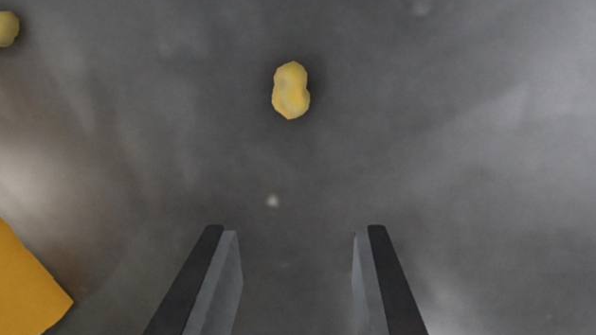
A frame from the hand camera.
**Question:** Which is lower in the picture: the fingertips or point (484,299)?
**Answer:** point (484,299)

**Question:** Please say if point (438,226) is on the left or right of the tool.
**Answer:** right

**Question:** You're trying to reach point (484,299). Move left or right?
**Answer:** right

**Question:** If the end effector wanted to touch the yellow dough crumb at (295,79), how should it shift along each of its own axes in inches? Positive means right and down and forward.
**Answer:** 0.0, -1.5, 1.2

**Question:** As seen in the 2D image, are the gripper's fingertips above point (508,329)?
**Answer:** yes

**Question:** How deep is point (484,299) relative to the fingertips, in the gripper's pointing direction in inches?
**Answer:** 1.5

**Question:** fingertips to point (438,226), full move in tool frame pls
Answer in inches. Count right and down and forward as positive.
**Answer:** 1.9, 0.6, 1.5

